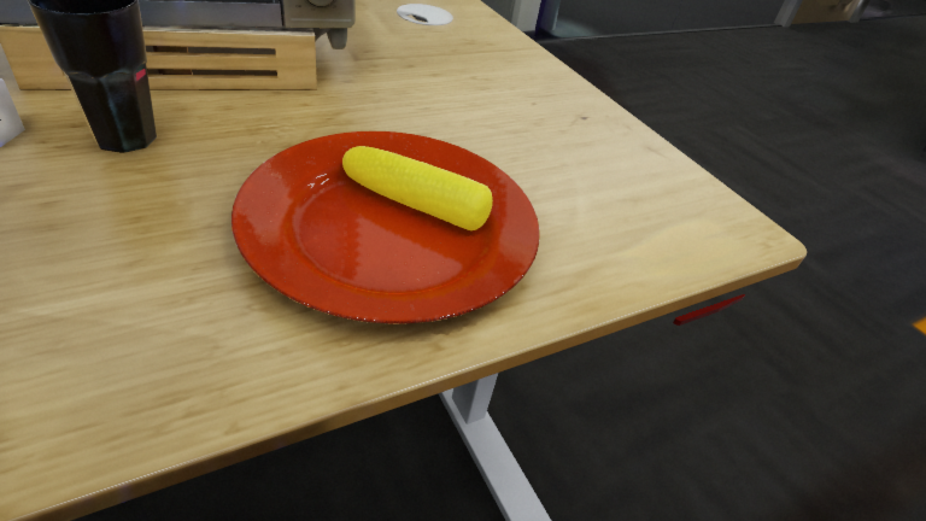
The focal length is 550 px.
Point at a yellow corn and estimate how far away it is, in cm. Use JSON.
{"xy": [369, 162], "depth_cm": 49.9}
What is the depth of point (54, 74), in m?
0.573
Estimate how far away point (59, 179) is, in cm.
48.0
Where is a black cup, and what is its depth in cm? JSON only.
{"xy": [122, 111], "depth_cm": 49.3}
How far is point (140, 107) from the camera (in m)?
0.503
